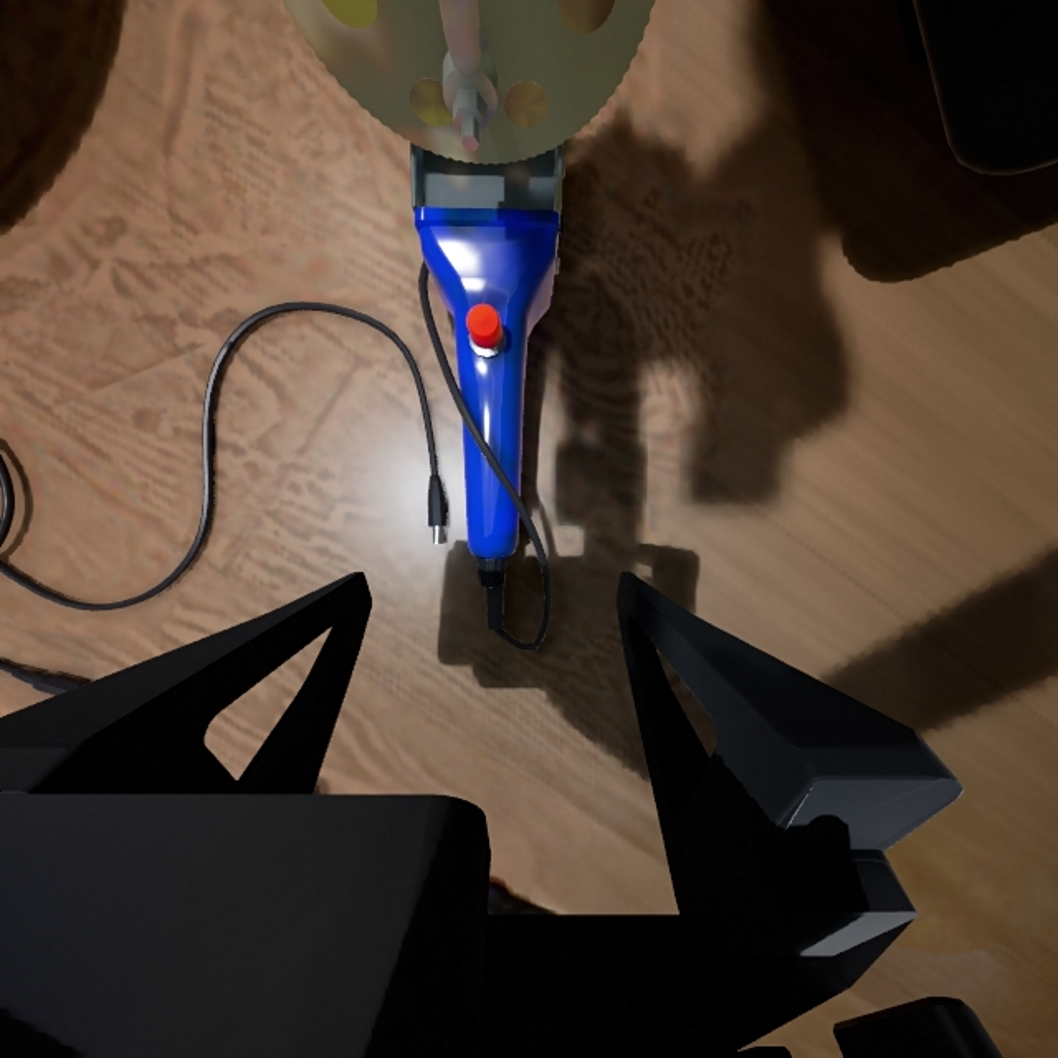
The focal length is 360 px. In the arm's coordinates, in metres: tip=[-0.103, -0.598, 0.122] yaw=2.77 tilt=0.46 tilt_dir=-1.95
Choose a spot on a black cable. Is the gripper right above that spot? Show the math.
Black cable: pixel (438, 513)
Spot straight below the gripper: (501, 563)
Error right in the image ≈ -0.034 m
Error up in the image ≈ 0.021 m
Image right, in the arm's axes = (cos(yaw), sin(yaw)) = (cos(2.77), sin(2.77)) = (-0.932, 0.363)
Image up, in the arm's axes = (-sin(yaw), cos(yaw)) = (-0.363, -0.932)
Move = error right · image right + error up · image up = -0.034 · (-0.932, 0.363) + 0.021 · (-0.363, -0.932) = (0.024, -0.032) m
New position = tip + move = (-0.103, -0.598) + (0.024, -0.032) = (-0.079, -0.630) m
Length of the move = √(0.024² + (-0.032)²) = 0.040 m
Lined up (within 0.02 m)? 0.040 ≥ 0.02, so no
